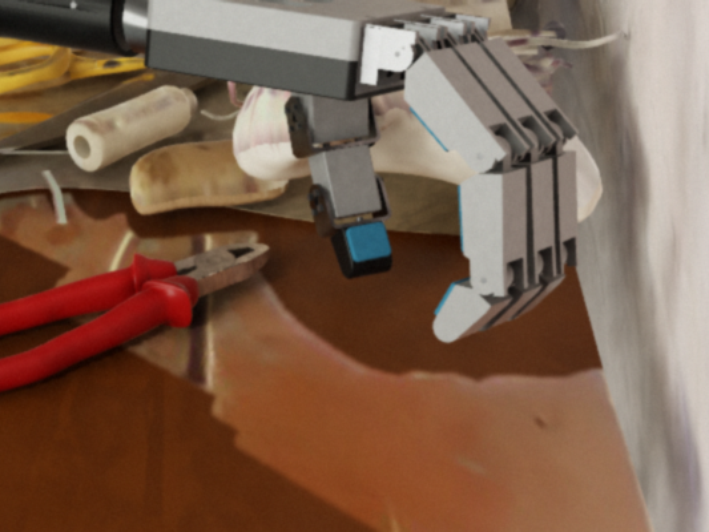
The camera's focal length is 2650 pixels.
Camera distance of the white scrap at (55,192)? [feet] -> 4.8
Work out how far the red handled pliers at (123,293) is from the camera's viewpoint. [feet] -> 4.5
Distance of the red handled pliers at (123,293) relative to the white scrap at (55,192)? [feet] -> 0.4
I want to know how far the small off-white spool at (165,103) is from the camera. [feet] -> 5.0
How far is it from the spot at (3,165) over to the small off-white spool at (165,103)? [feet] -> 0.3
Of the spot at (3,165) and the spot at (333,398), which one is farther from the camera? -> spot at (3,165)
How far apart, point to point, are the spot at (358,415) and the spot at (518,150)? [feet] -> 0.5
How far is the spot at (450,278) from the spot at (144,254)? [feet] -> 0.5
